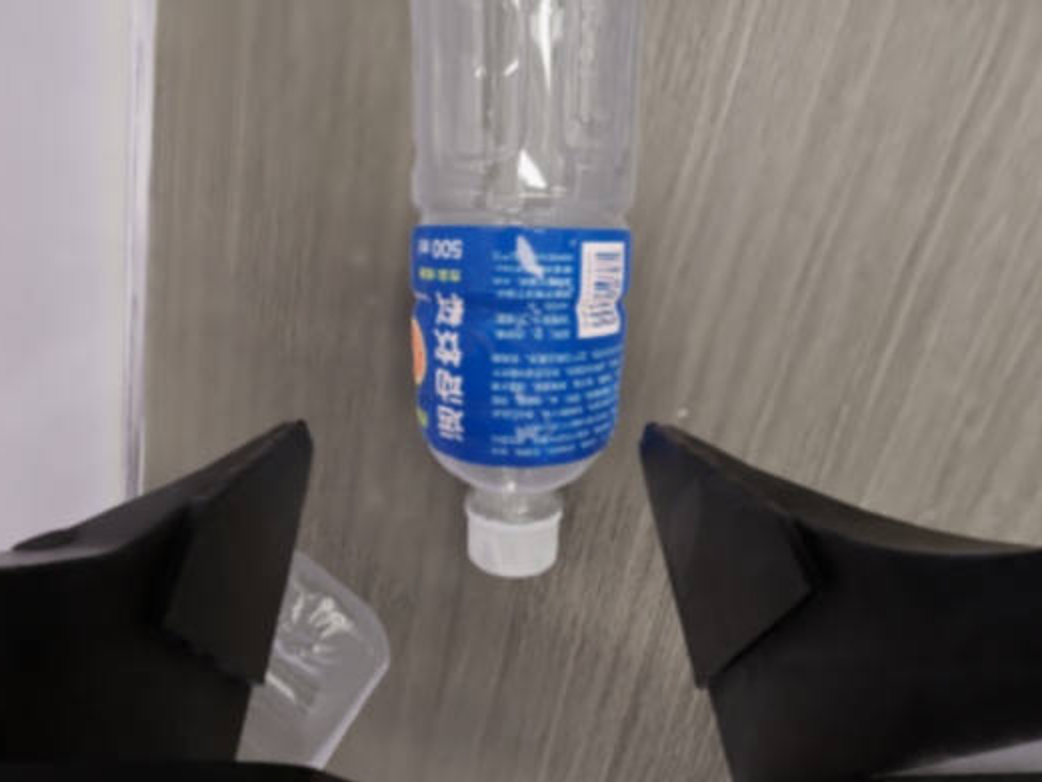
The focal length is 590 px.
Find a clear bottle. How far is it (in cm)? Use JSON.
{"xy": [529, 141], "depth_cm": 13.8}
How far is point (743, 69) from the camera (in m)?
0.177
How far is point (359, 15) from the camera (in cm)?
20.5
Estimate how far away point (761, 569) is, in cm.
9.3
